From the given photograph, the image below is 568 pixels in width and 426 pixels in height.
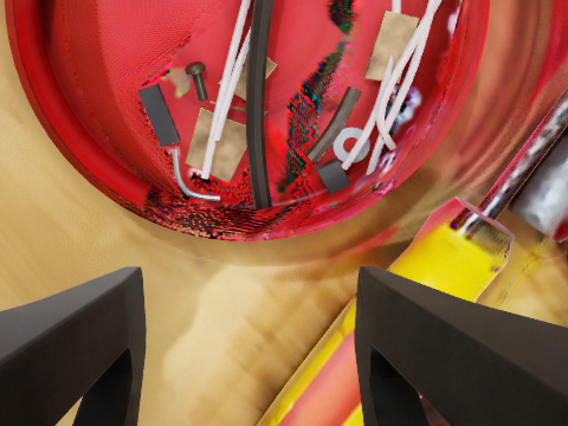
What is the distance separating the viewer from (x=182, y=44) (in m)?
0.190

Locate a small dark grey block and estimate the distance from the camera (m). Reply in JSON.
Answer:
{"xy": [162, 131], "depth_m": 0.194}

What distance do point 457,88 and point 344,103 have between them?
0.029m

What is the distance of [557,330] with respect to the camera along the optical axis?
0.069m

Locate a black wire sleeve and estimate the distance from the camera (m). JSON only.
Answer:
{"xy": [255, 136], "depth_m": 0.192}

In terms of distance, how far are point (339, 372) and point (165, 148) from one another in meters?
0.075

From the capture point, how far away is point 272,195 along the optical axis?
0.666 feet

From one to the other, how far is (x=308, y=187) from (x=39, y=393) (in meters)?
0.143

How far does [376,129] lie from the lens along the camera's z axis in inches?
7.78

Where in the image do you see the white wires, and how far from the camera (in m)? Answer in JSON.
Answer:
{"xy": [420, 39], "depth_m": 0.187}

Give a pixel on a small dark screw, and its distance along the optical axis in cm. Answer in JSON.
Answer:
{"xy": [198, 68], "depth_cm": 18.8}

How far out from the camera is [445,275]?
0.188 meters

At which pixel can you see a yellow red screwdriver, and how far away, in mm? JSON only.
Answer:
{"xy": [457, 265], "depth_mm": 187}

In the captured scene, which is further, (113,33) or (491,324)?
(113,33)

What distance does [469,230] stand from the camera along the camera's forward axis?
0.612 feet

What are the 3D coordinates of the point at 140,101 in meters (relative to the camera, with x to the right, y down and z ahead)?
(-0.038, -0.030, 0.194)

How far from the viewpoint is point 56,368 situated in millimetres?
69

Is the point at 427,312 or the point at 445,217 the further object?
the point at 445,217

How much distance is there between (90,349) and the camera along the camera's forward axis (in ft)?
0.267

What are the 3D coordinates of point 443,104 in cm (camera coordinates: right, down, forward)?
(3.9, -2.7, 18.5)

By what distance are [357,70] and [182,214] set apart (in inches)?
2.32

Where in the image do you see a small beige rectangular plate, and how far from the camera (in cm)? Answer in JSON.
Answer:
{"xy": [395, 31], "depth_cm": 18.7}

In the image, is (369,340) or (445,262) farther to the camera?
(445,262)
